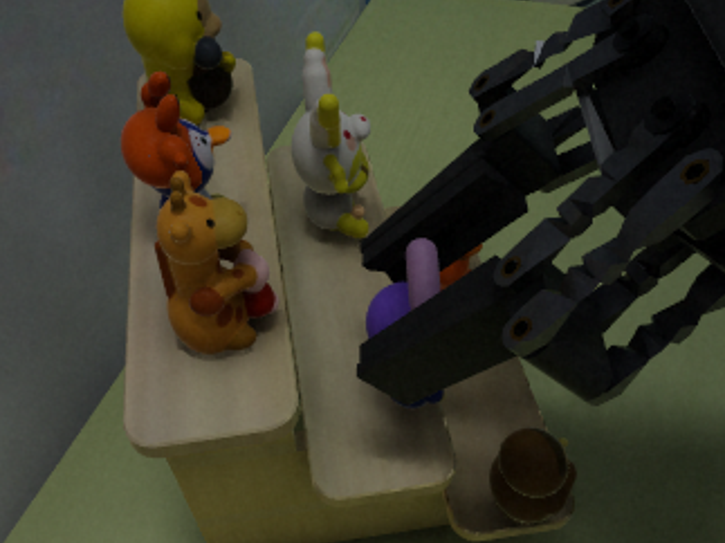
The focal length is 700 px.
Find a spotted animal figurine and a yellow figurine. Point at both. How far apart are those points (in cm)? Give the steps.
Spotted animal figurine: at (214, 227), depth ~ 18.7 cm
Yellow figurine: at (180, 43), depth ~ 26.5 cm
Gap in the image plane ~ 8.6 cm
Depth gap = 26.5 - 18.7 = 7.8 cm
Straight-line distance = sqrt(gap in the image plane**2 + depth gap**2) = sqrt(8.6**2 + 7.8**2) = 11.6 cm
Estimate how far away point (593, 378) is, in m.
0.17
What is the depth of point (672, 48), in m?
0.17
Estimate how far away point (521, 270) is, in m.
0.17
